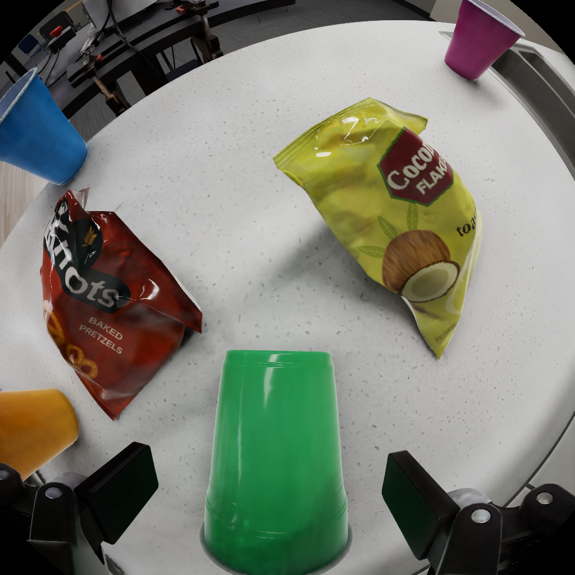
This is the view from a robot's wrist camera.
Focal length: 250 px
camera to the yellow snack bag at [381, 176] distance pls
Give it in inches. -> Roughly 4 inches.
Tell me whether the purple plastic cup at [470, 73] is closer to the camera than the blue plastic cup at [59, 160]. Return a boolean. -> false
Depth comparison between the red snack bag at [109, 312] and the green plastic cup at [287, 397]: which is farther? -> The red snack bag is the farther one.
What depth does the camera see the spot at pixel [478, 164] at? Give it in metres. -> Close to 0.18 metres.
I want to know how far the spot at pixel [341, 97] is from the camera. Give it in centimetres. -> That's 19 centimetres.
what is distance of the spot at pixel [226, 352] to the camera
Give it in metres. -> It's roughly 0.12 metres from the lens.
